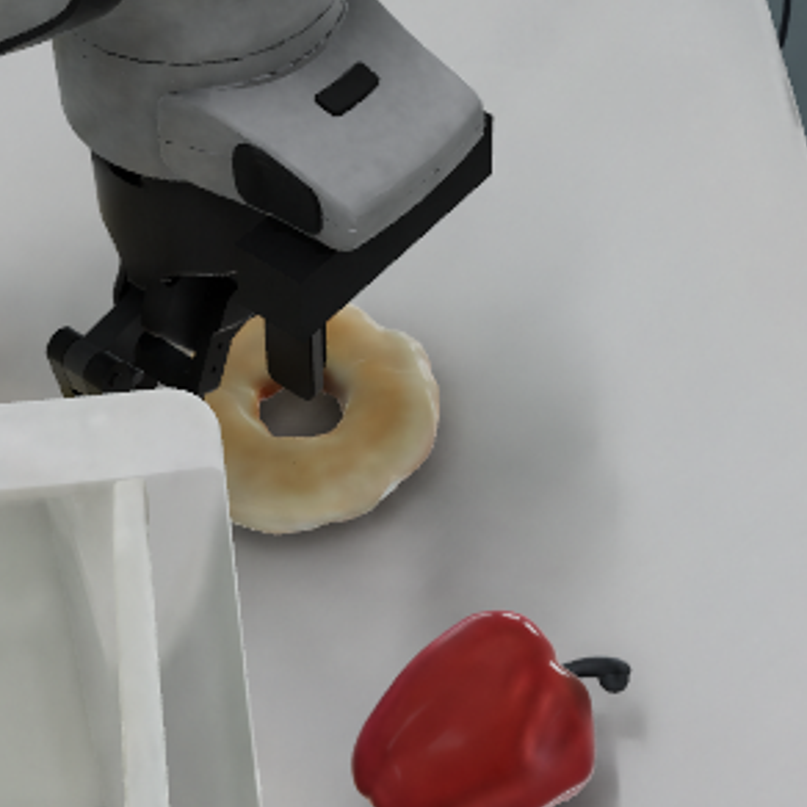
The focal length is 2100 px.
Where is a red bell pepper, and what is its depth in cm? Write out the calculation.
Pixel: (487, 722)
Endpoints: (389, 686), (591, 776)
Apparent size = √((591 − 389)² + (776 − 686)²) = 221 px
Real size ≈ 6.9 cm
Depth = focal length × real size / apparent size = 2100 × 6.9 / 221 = 65.6 cm
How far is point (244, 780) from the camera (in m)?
0.48
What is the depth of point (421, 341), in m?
0.84
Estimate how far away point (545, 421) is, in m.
0.81
